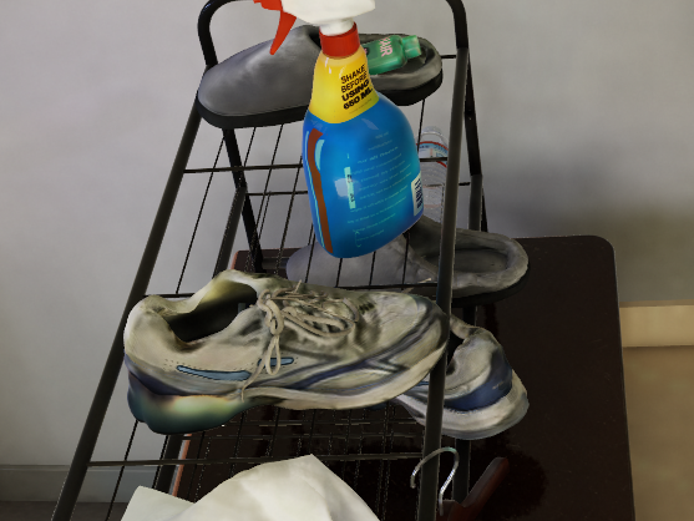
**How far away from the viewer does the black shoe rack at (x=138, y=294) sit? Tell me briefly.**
Somewhere near 1.28 m.

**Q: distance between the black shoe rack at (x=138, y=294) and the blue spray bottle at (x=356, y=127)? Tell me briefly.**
Around 0.26 m, point to point.

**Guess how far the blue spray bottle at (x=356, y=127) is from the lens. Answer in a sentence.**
Its depth is about 1.21 m.

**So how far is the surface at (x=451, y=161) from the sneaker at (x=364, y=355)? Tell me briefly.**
0.31 m

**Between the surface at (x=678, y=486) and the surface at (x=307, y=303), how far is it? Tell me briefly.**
approx 0.65 m

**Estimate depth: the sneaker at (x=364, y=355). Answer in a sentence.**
Its depth is about 1.13 m.

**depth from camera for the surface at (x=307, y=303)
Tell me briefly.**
Roughly 1.12 m from the viewpoint.

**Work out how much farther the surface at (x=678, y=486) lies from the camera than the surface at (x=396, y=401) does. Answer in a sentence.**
That's about 0.23 m.

